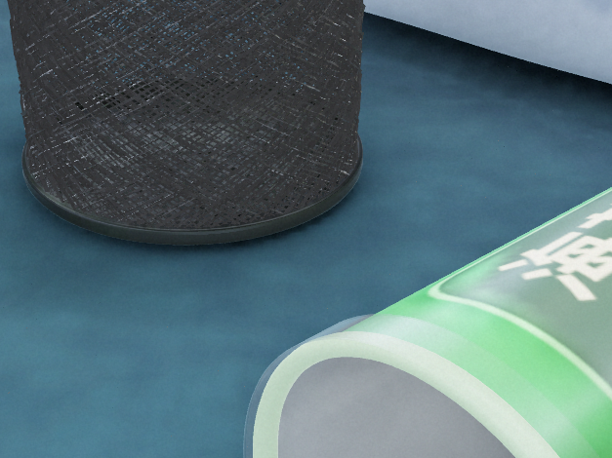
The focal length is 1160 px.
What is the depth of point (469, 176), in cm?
29.9
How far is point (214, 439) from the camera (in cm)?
20.9
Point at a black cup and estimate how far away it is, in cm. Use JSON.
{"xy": [179, 190], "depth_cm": 25.7}
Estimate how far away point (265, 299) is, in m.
0.248
